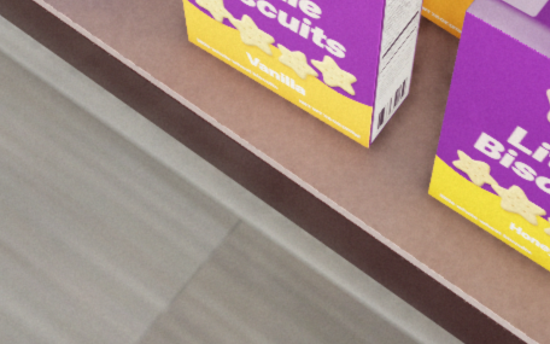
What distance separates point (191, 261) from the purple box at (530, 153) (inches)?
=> 10.7
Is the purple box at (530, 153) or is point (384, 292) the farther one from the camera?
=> point (384, 292)
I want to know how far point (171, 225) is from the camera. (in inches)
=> 32.0
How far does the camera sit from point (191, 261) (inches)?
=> 31.5
